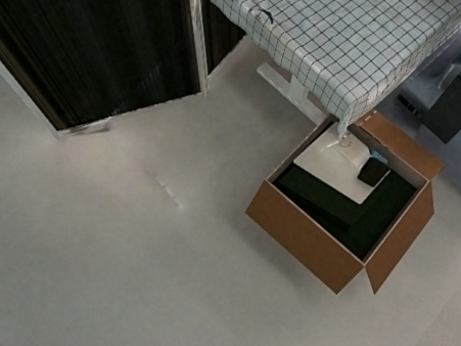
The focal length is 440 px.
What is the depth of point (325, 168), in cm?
152.0
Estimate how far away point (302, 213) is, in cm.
144.9
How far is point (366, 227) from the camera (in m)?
1.544
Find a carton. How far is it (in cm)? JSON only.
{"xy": [337, 239], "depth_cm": 151.6}
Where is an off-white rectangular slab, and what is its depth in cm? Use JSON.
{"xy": [327, 163], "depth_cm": 152.9}
